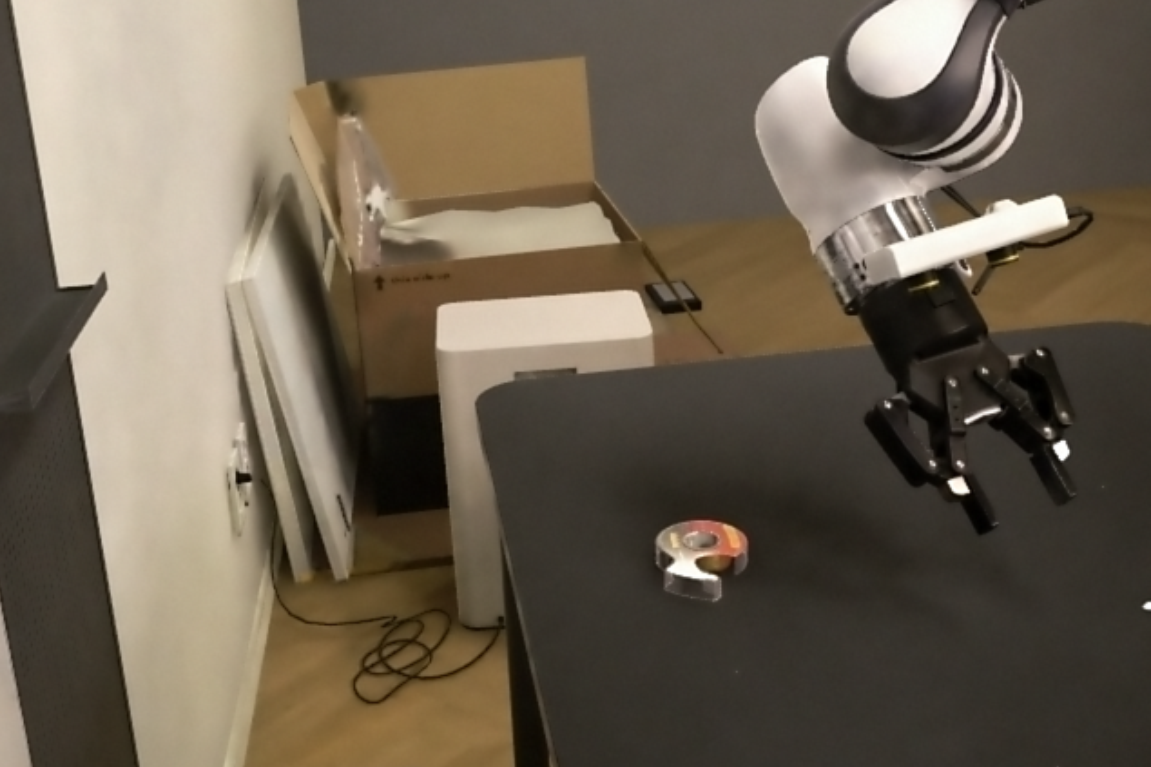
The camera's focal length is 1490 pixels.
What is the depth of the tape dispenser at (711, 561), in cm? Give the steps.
Physical size ≈ 6.7 cm
Edges: (656, 561), (748, 561)
Size in the image = 748 - 656 = 92 px
Distance from the camera = focal length · physical size / size in the image = 1490 · 6.7 / 92 = 108.5 cm
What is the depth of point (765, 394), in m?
1.404
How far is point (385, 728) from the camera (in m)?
2.226
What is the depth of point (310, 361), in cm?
283.3
